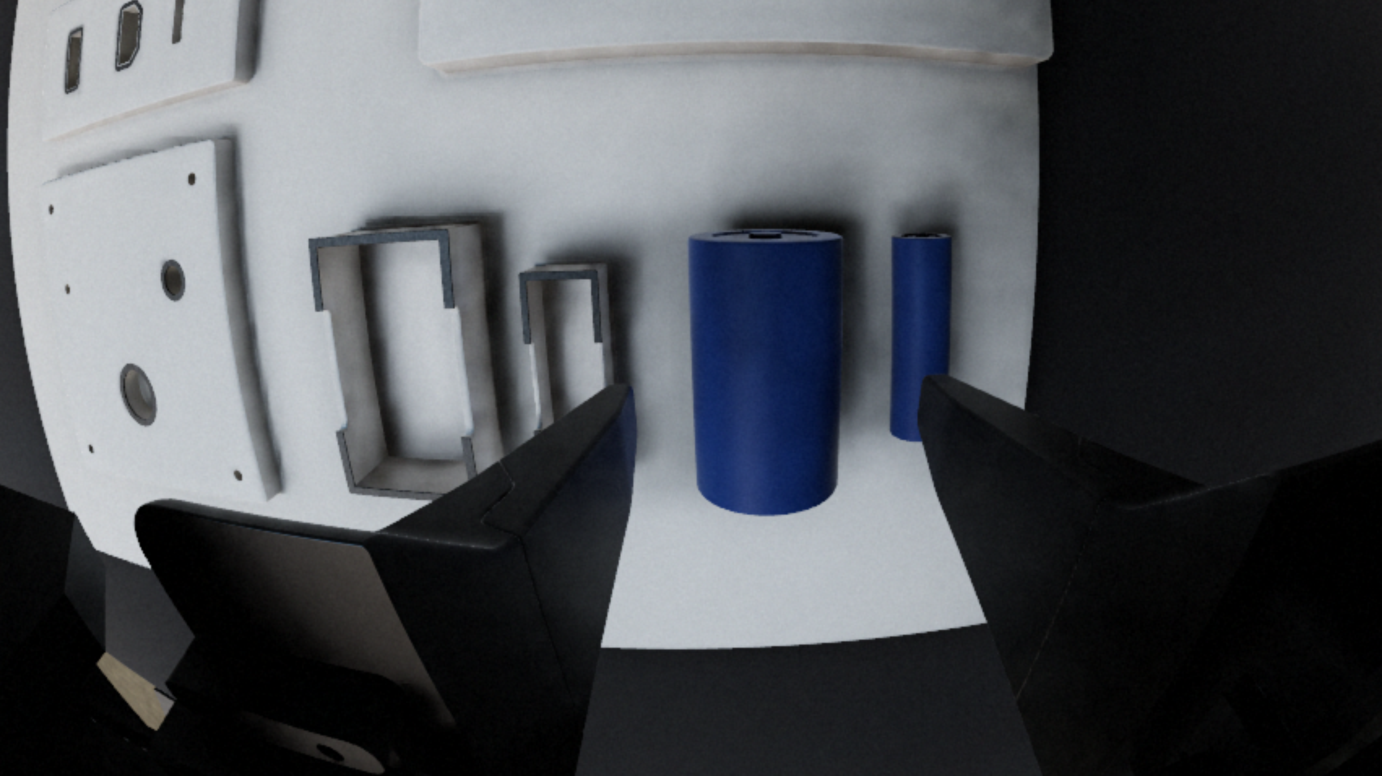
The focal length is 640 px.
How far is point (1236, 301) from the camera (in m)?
0.167
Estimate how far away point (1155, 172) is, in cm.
15.8
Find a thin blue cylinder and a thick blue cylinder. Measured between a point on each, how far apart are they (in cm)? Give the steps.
Thin blue cylinder: pixel (913, 284), depth ~ 14.1 cm
Thick blue cylinder: pixel (786, 362), depth ~ 12.3 cm
Offset across the image ~ 3.4 cm
Depth offset = 14.1 - 12.3 = 1.8 cm
Distance = sqrt(offset across the image**2 + depth offset**2) = sqrt(3.4**2 + 1.8**2) = 3.8 cm
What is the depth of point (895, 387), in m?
0.149
